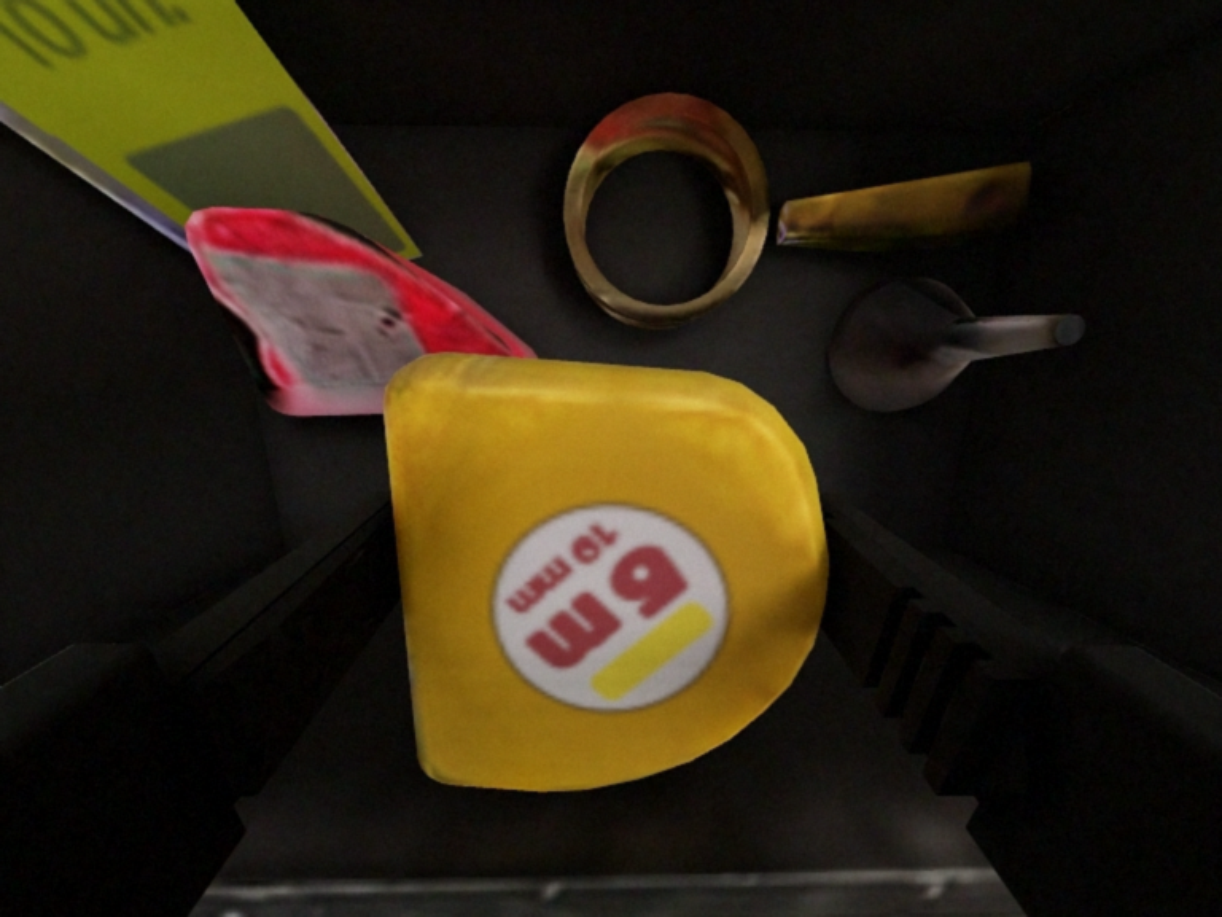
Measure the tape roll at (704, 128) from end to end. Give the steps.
Actual span ~ 8.3 cm
Endpoints: (568, 242), (766, 176)
Span in the image = sqrt((766 - 568)**2 + (242 - 176)**2) = 209 px
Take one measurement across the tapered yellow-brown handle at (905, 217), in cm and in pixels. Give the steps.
Actual span ~ 2.8 cm
Endpoints: (900, 183), (911, 249)
Span in the image = sqrt((911 - 900)**2 + (249 - 183)**2) = 67 px
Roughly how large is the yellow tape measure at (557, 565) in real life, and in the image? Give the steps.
Actual span ~ 6.1 cm
Endpoints: (401, 581), (825, 540)
Span in the image = sqrt((825 - 401)**2 + (581 - 540)**2) = 426 px
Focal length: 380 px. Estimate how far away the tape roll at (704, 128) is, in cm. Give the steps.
Depth = focal length * actual span / span in the image = 380 * 8.3 / 209 = 15.1 cm
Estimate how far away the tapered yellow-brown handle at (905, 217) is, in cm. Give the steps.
Depth = focal length * actual span / span in the image = 380 * 2.8 / 67 = 15.9 cm
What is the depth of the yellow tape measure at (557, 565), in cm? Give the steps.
Depth = focal length * actual span / span in the image = 380 * 6.1 / 426 = 5.4 cm
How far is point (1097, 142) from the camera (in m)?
0.147
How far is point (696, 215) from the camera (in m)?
0.176
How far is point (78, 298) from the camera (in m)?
0.128
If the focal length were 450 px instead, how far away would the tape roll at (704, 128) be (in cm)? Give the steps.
Depth = focal length * actual span / span in the image = 450 * 8.3 / 209 = 17.9 cm
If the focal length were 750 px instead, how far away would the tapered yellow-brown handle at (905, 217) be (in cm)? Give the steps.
Depth = focal length * actual span / span in the image = 750 * 2.8 / 67 = 31.3 cm
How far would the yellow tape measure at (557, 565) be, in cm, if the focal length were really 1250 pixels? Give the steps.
Depth = focal length * actual span / span in the image = 1250 * 6.1 / 426 = 17.9 cm
